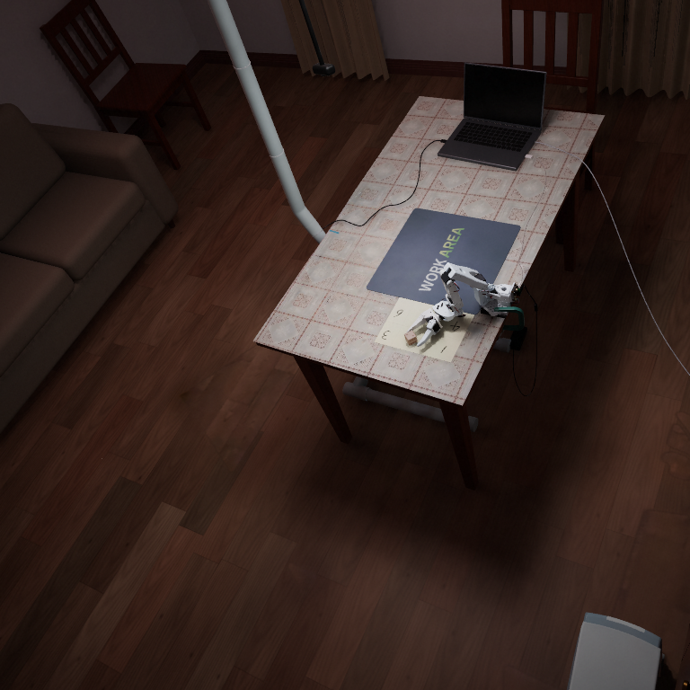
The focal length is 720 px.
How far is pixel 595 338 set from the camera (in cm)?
293.5

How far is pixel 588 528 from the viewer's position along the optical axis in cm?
247.5

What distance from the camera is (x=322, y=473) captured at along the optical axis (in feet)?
9.395

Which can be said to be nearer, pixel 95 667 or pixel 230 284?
pixel 95 667

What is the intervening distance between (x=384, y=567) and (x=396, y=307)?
959 mm

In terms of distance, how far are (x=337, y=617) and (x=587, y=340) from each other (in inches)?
58.19

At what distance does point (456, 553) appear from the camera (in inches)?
99.78

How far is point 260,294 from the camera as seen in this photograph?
357.0cm

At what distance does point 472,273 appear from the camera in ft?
6.918

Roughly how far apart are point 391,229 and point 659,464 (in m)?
1.272

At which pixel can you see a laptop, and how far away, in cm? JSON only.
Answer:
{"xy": [515, 100], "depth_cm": 261.7}

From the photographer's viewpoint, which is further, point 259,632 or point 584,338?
point 584,338

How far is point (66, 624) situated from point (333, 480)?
1.159 meters

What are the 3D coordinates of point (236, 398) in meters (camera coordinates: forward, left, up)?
(3.204, 0.485, -0.239)

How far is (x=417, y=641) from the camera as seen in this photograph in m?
2.389

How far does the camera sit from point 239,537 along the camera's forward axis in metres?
2.782

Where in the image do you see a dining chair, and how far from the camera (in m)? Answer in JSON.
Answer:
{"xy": [552, 4], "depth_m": 2.885}

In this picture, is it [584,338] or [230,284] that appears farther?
[230,284]

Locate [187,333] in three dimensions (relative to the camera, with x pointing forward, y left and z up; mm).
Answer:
(3527, 778, 55)
